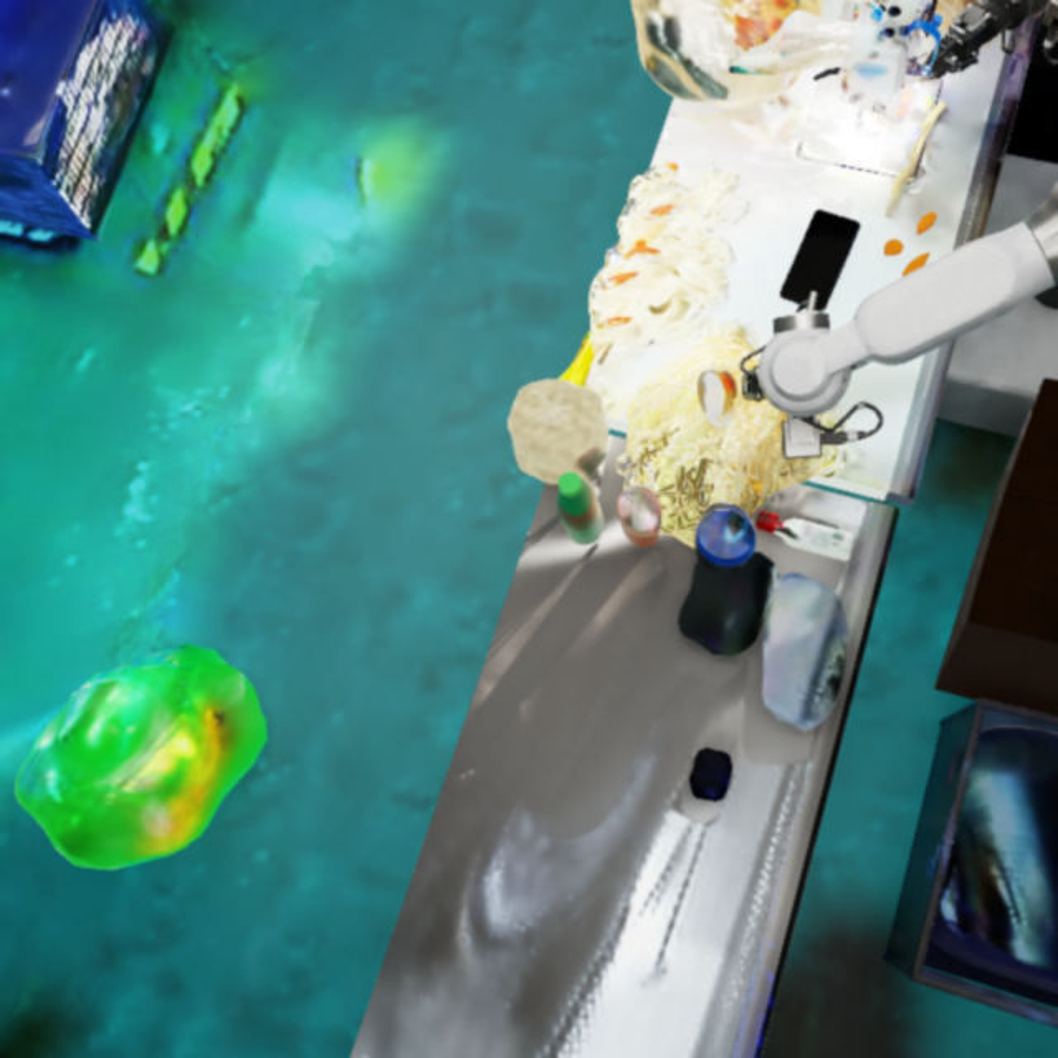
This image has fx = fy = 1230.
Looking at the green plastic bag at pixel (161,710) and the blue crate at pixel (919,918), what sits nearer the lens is the blue crate.
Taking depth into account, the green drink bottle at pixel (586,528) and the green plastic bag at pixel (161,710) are one hundred eight centimetres apart.
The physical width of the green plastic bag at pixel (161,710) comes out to forty-six centimetres.
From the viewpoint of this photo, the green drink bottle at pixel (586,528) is one hundred sixty-six centimetres away.
